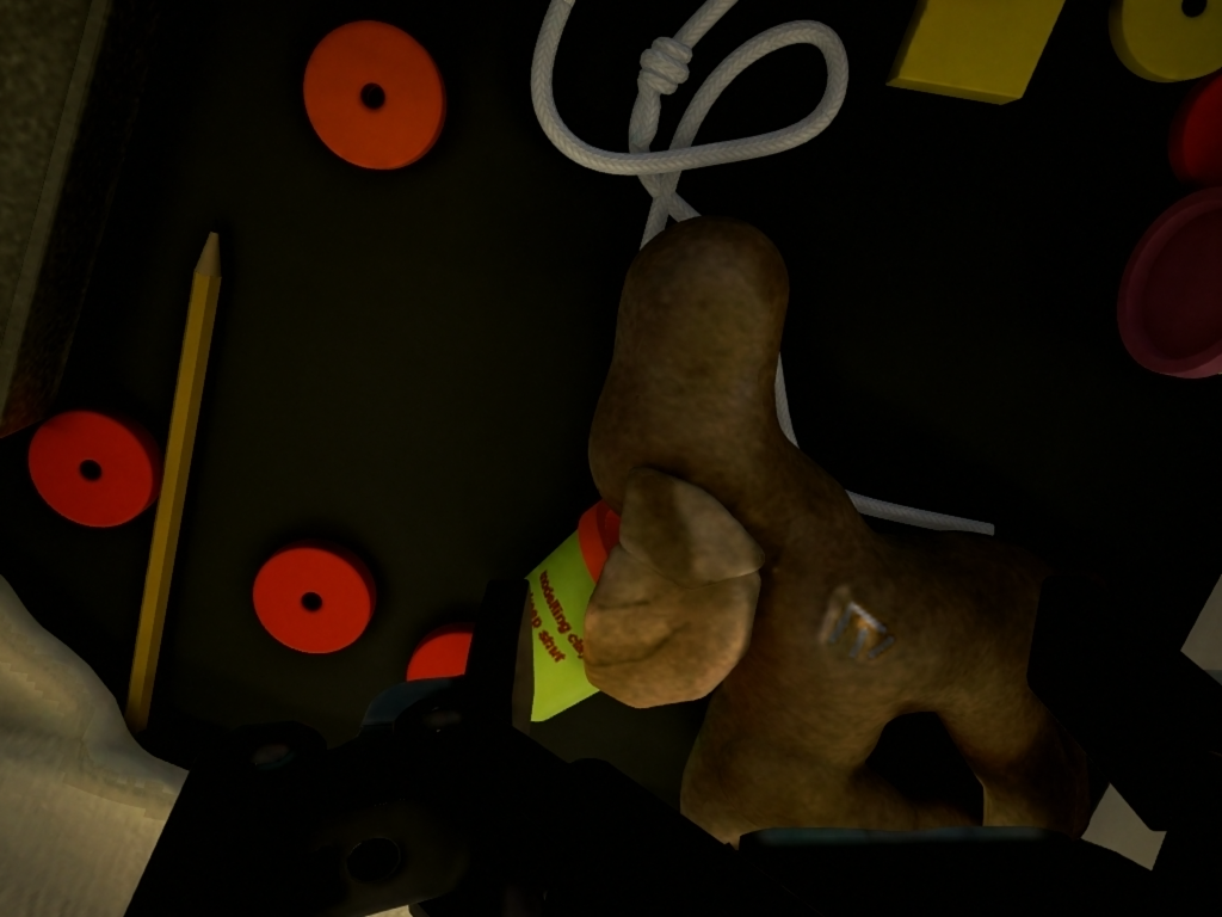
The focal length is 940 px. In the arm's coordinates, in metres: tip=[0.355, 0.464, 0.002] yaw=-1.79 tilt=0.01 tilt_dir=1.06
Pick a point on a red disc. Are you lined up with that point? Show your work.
Red disc: at (78, 439)
Going straight down, the gripper lands at: (726, 476)
Gap right in the picture ≈ -0.181 m
Gap up in the picture ≈ -0.003 m
Picture right, in the arm's axes = (cos(yaw), sin(yaw)) = (cos(-1.79), sin(-1.79)) = (-0.217, -0.976)
Picture up, in the arm's axes = (-sin(yaw), cos(yaw)) = (0.976, -0.217)
Move = gap right * picture right + gap up * picture up = -0.181 * (-0.217, -0.976) + (-0.003) * (0.976, -0.217) = (0.036, 0.177) m
New position = tip + move = (0.355, 0.464) + (0.036, 0.177) = (0.391, 0.641) m
Distance to move = sqrt(0.036^2 + 0.177^2) = 0.181 m
Lined up (within 0.02 m)? 0.181 >= 0.02, so no
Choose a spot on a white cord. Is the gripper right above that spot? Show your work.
White cord: at (668, 54)
Going straight down, the gripper lands at: (726, 476)
Gap right in the picture ≈ -0.013 m
Gap up in the picture ≈ 0.099 m
Picture right, in the arm's axes = (cos(yaw), sin(yaw)) = (cos(-1.79), sin(-1.79)) = (-0.217, -0.976)
Picture up, in the arm's axes = (-sin(yaw), cos(yaw)) = (0.976, -0.217)
Move = gap right * picture right + gap up * picture up = -0.013 * (-0.217, -0.976) + 0.099 * (0.976, -0.217) = (0.099, -0.009) m
New position = tip + move = (0.355, 0.464) + (0.099, -0.009) = (0.454, 0.455) m
Distance to move = sqrt(0.099^2 + (-0.009)^2) = 0.099 m
Lined up (within 0.02 m)? 0.099 >= 0.02, so no
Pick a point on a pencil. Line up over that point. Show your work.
Pencil: at (134, 715)
Going straight down, the gripper lands at: (726, 476)
Gap right in the picture ≈ -0.180 m
Gap up in the picture ≈ -0.095 m
Picture right, in the arm's axes = (cos(yaw), sin(yaw)) = (cos(-1.79), sin(-1.79)) = (-0.217, -0.976)
Picture up, in the arm's axes = (-sin(yaw), cos(yaw)) = (0.976, -0.217)
Move = gap right * picture right + gap up * picture up = -0.180 * (-0.217, -0.976) + (-0.095) * (0.976, -0.217) = (-0.054, 0.196) m
New position = tip + move = (0.355, 0.464) + (-0.054, 0.196) = (0.301, 0.660) m
Distance to move = sqrt((-0.054)^2 + 0.196^2) = 0.203 m
Lined up before moving (within 0.02 m)? 0.203 >= 0.02, so no
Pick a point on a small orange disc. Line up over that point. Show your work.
Small orange disc: at (413, 103)
Going straight down, the gripper lands at: (726, 476)
Gap right in the picture ≈ -0.079 m
Gap up in the picture ≈ 0.087 m
Picture right, in the arm's axes = (cos(yaw), sin(yaw)) = (cos(-1.79), sin(-1.79)) = (-0.217, -0.976)
Picture up, in the arm's axes = (-sin(yaw), cos(yaw)) = (0.976, -0.217)
Move = gap right * picture right + gap up * picture up = -0.079 * (-0.217, -0.976) + 0.087 * (0.976, -0.217) = (0.102, 0.058) m
New position = tip + move = (0.355, 0.464) + (0.102, 0.058) = (0.457, 0.522) m
Distance to move = sqrt(0.102^2 + 0.058^2) = 0.117 m
Lined up before moving (within 0.02 m)? 0.117 >= 0.02, so no
